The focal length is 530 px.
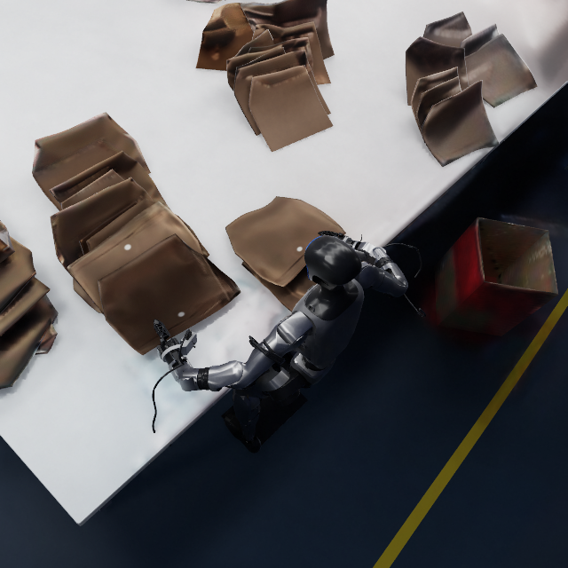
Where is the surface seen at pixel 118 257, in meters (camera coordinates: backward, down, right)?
(-1.603, -0.080, -0.505)

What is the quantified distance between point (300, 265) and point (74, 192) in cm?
76.4

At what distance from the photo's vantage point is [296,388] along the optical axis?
1.708 metres

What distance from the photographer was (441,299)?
9.135ft

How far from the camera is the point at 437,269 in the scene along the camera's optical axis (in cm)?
291.0

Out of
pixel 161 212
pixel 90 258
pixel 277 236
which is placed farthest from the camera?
pixel 277 236

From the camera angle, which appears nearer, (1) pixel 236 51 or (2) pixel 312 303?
(2) pixel 312 303

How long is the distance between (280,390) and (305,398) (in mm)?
746

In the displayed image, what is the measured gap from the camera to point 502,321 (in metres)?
2.689

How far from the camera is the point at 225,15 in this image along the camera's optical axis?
2.298 meters

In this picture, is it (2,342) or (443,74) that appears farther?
(443,74)

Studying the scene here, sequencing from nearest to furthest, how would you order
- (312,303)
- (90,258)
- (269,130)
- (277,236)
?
(312,303)
(90,258)
(277,236)
(269,130)

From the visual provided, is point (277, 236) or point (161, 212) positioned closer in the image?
point (161, 212)

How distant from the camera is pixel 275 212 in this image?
6.356ft

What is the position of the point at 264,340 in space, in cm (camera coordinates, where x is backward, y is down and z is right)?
(-138.8, 14.9, -5.0)

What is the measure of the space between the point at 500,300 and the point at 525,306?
0.145 meters

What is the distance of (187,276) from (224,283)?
128 millimetres

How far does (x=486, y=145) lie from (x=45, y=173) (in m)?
1.872

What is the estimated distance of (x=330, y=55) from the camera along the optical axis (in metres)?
2.499

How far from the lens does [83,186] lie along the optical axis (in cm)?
168.5

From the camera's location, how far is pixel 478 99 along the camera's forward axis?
95.19 inches

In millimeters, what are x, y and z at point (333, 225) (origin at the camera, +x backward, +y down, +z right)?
(-1927, -213, 181)

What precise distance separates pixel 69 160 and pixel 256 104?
2.545 ft
